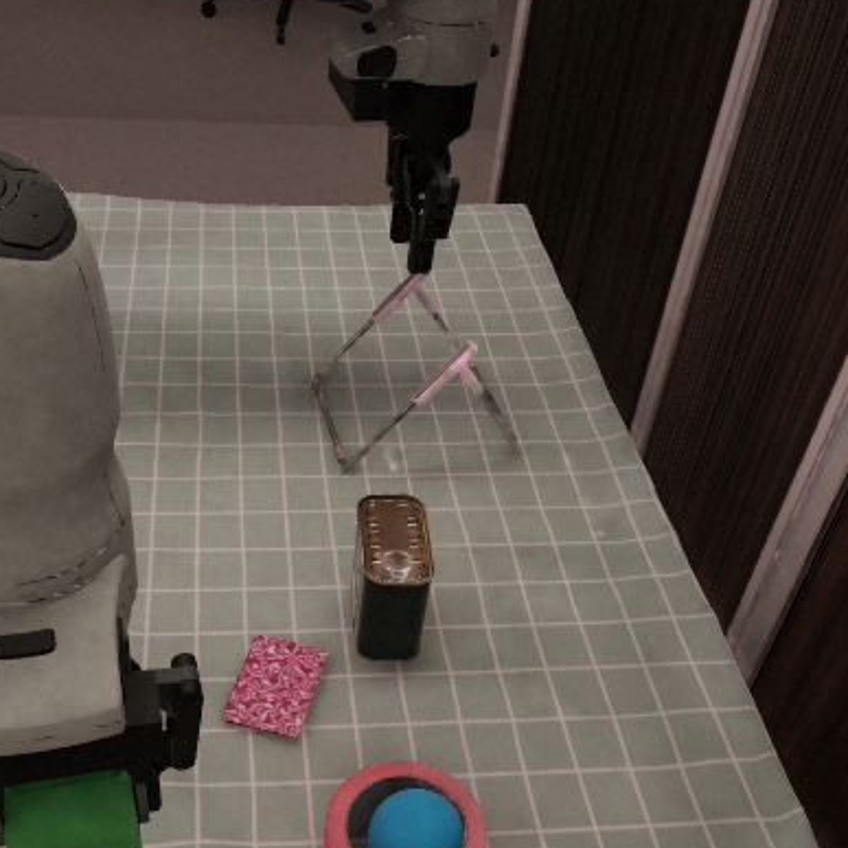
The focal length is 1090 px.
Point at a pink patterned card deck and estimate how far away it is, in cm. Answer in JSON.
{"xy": [274, 662], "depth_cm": 82.5}
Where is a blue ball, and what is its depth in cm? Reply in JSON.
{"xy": [410, 846], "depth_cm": 66.5}
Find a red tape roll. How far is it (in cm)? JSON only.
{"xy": [364, 792], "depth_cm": 70.6}
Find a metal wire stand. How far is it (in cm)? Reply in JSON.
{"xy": [476, 384], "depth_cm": 96.0}
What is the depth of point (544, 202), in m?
1.656
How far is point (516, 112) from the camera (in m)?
1.670
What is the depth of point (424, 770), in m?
0.715
